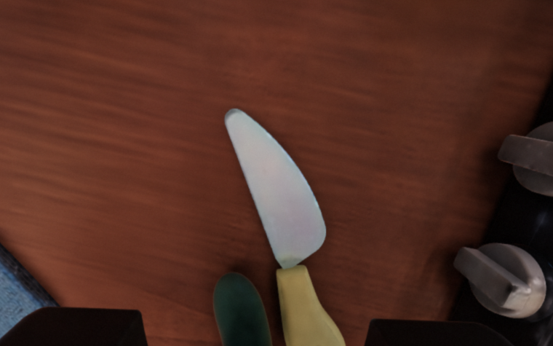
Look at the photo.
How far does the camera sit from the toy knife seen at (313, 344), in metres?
0.130 m.
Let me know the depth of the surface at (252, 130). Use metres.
0.117 m.
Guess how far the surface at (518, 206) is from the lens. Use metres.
0.128 m.
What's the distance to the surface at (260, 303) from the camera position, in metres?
0.124 m.
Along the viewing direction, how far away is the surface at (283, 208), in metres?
0.125 m.
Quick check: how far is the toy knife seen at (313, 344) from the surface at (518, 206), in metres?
0.103 m.
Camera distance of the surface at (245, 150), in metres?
0.119 m.
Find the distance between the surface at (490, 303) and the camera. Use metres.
0.120 m.
